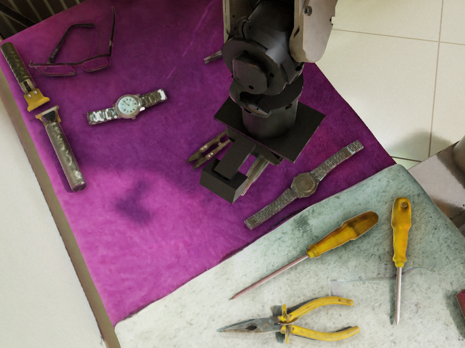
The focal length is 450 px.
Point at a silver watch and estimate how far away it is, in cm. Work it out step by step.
Position in the image: (301, 181)
Opposite edges: (245, 223), (362, 146)
Size in pixels = √((362 - 245)² + (223 - 146)²) = 140 px
True size ≈ 20.0 cm
Distance from the camera = focal length × true size / size in pixels = 450 × 20.0 / 140 = 64.3 cm
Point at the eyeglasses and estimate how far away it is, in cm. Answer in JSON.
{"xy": [58, 68], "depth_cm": 72.5}
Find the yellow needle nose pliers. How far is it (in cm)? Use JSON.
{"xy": [266, 322], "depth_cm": 55.2}
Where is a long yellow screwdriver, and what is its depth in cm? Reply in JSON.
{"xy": [323, 245], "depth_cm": 57.4}
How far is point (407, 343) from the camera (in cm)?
53.8
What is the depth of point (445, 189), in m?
1.13
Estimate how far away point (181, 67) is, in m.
0.73
